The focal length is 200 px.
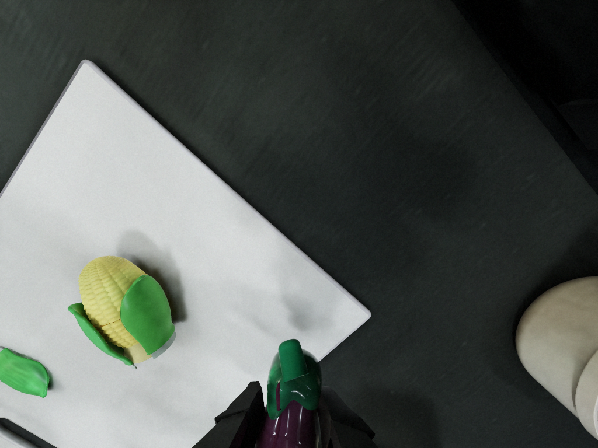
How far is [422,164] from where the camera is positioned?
0.487ft

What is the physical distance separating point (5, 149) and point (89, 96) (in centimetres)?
8.4

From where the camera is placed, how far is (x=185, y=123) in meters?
0.143

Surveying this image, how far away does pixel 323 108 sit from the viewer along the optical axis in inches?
5.54

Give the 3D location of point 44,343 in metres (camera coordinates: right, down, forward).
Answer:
(-0.222, 0.104, 0.172)

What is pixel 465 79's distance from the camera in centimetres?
13.7

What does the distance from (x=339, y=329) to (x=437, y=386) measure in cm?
11.8

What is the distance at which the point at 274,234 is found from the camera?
0.502ft

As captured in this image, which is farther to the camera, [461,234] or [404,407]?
[404,407]

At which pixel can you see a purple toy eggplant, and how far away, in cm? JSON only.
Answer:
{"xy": [301, 380], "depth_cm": 9.6}

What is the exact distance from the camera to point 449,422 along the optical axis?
19.9cm

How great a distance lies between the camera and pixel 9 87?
0.452 ft

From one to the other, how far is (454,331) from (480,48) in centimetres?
22.0

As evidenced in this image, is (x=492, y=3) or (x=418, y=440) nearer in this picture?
(x=492, y=3)

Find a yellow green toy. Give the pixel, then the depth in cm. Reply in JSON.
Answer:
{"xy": [146, 314], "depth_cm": 13.3}

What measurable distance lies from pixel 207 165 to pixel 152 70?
0.231ft

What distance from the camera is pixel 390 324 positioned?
0.176 meters

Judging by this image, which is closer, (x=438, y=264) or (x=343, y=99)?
(x=343, y=99)

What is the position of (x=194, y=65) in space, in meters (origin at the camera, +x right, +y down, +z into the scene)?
(-0.071, -0.109, 0.135)

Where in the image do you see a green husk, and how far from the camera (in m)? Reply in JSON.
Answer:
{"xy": [11, 368], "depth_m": 0.168}
